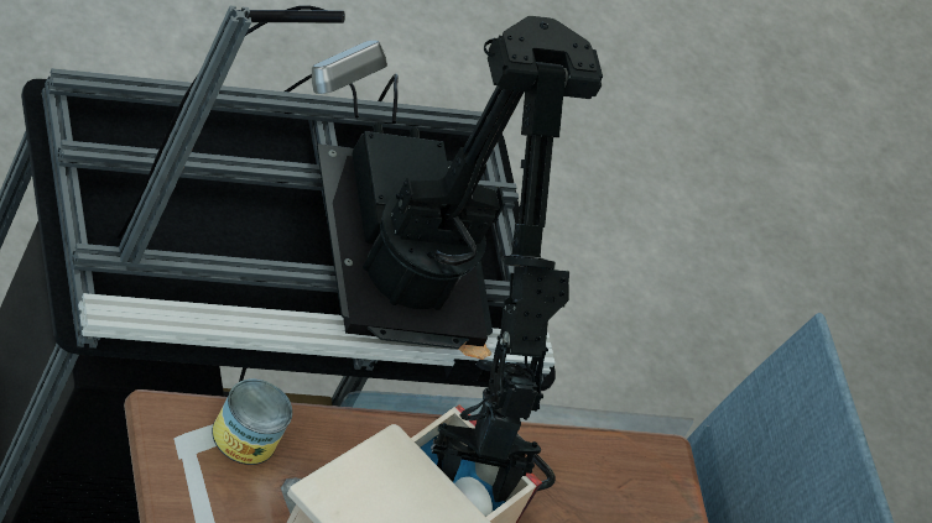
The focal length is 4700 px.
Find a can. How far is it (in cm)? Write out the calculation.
Position in the image: (270, 413)
Edge pixels: (232, 459), (272, 383)
Span in the image = √((272 − 232)² + (459 − 383)²) = 86 px
True span ≈ 8.2 cm
Depth = focal length × true span ÷ span in the image = 4700 × 8.2 ÷ 86 = 448.1 cm
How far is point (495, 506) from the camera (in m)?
4.49
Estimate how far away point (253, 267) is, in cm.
466.0
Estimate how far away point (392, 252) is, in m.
4.62
